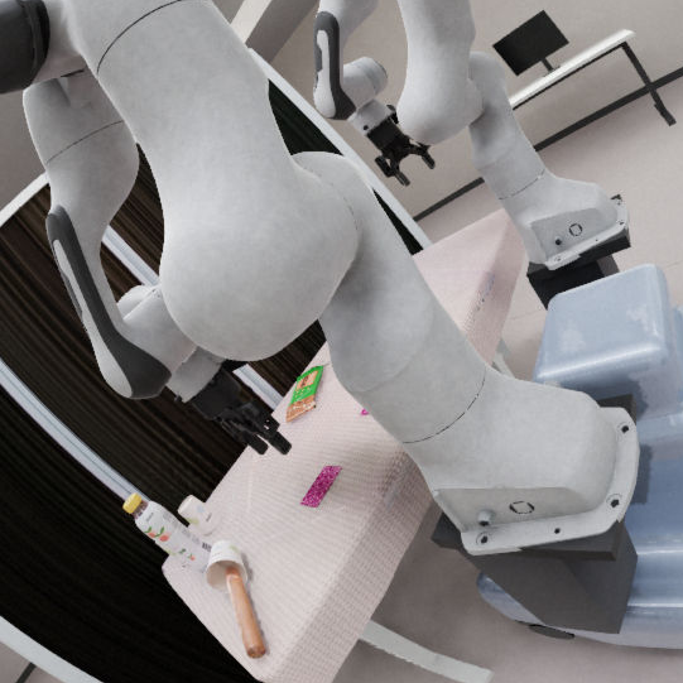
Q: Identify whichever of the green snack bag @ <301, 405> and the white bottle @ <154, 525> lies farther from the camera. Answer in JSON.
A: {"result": "green snack bag"}
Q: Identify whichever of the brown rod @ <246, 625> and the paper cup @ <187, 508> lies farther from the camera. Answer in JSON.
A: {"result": "paper cup"}
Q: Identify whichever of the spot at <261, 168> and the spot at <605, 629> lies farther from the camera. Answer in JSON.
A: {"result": "spot at <605, 629>"}
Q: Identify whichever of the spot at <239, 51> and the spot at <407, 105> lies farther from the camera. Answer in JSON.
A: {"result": "spot at <407, 105>"}
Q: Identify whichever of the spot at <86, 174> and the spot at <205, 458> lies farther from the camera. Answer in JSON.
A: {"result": "spot at <205, 458>"}
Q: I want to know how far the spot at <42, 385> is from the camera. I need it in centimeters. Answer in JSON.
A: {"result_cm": 93.5}
